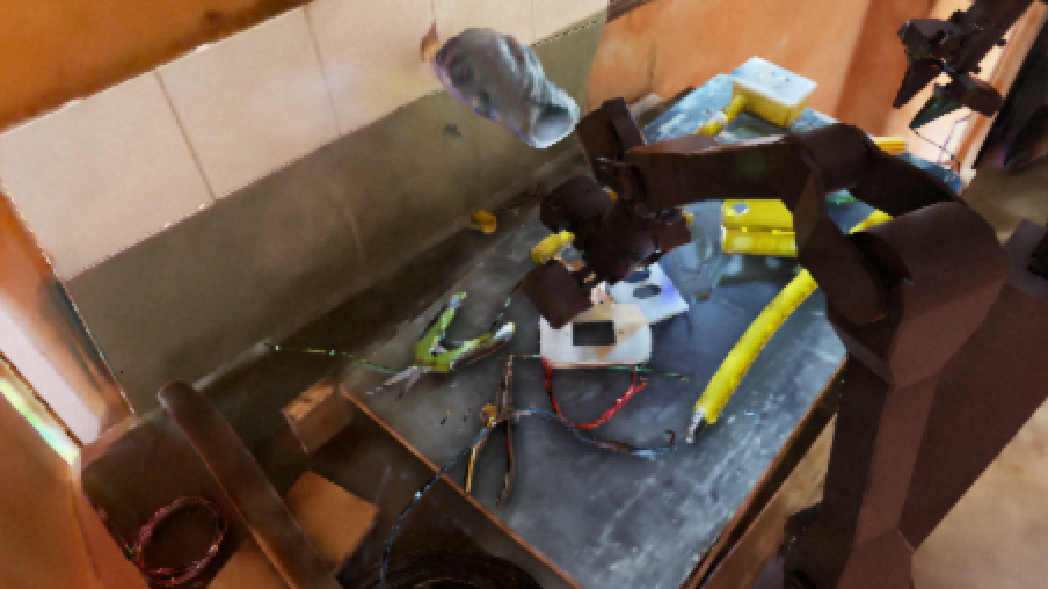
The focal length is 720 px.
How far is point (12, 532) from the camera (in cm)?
65.7
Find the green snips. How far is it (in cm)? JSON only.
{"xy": [427, 342], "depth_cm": 78.0}
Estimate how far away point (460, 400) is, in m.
0.746
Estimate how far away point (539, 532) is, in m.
0.650
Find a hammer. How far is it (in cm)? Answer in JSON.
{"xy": [288, 539], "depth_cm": 67.8}
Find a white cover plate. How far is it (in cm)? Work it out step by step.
Position in the image: (634, 344)
Edge pixels: (538, 337), (650, 333)
Size in pixels = √((650 − 538)² + (337 − 333)²) = 112 px
True size ≈ 12.4 cm
Distance = focal length × true size ÷ size in pixels = 720 × 12.4 ÷ 112 = 79.7 cm
